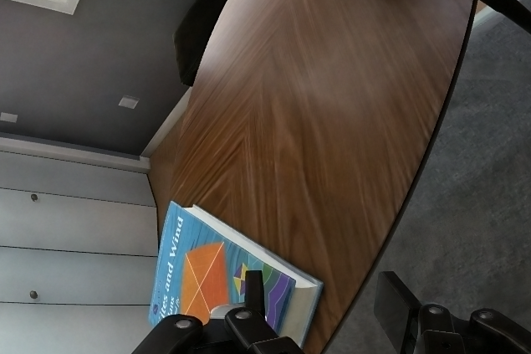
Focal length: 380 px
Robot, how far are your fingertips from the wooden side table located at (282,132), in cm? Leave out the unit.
19.9
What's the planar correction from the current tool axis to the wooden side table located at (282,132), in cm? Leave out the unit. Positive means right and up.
(-0.2, +6.2)
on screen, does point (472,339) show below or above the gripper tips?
below
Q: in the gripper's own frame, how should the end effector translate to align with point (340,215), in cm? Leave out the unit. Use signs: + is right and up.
(+3.4, +0.7)
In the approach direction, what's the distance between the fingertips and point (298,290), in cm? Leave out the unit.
8.7
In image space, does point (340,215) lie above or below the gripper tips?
above
